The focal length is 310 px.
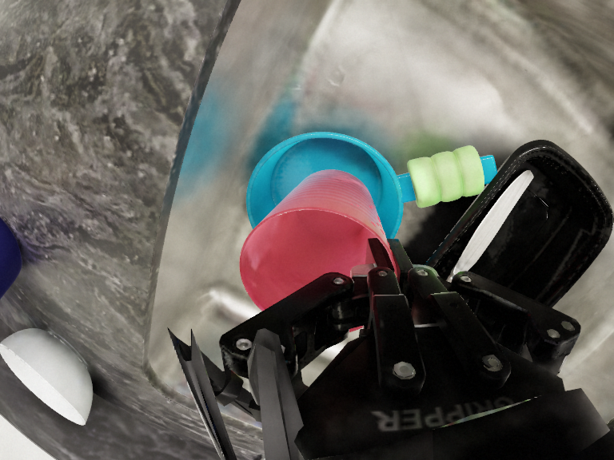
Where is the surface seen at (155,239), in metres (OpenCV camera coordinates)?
(-0.075, 0.005, 0.143)

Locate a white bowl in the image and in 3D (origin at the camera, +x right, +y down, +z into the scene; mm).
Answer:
[42, 349], at (-231, 104, 190)

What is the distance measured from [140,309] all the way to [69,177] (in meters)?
0.091

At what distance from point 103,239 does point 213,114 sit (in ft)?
0.302

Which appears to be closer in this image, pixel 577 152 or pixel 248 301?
pixel 577 152

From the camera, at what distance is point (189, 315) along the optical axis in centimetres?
29.9

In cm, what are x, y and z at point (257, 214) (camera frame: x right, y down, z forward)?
(-4.0, -1.3, 25.2)

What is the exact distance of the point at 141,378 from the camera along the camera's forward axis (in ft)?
0.730

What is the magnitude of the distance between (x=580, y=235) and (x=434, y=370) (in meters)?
0.271

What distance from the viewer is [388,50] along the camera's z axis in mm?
206

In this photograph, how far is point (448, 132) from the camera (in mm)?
230

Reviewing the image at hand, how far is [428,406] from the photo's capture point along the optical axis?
6.4cm

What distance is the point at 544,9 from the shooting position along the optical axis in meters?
0.129

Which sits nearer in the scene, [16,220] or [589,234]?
[16,220]

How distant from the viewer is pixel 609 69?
12.7cm

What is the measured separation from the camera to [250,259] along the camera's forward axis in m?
0.161

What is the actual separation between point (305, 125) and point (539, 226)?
244mm

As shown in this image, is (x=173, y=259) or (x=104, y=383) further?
(x=104, y=383)
